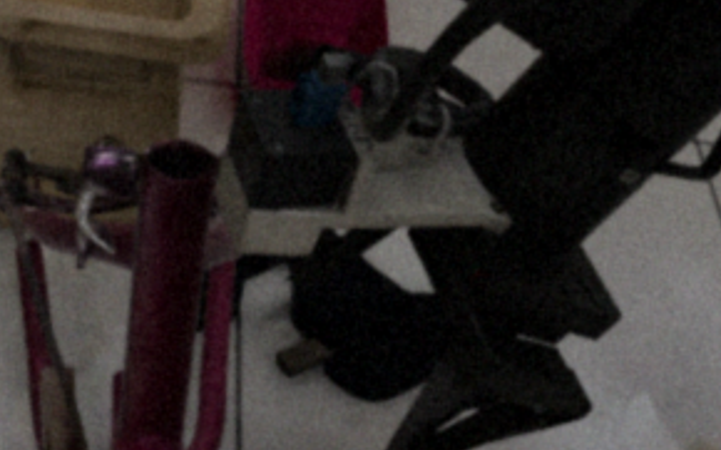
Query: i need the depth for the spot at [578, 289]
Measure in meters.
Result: ~0.459m
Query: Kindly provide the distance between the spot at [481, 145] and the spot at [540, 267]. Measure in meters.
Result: ~0.046m
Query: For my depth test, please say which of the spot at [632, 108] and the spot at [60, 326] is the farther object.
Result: the spot at [60, 326]
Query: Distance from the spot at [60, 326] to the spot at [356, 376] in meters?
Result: ~0.201m
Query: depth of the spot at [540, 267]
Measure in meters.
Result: ~0.451m
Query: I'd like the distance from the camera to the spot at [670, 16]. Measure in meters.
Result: ~0.414m
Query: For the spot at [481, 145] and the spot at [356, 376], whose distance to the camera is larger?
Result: the spot at [356, 376]
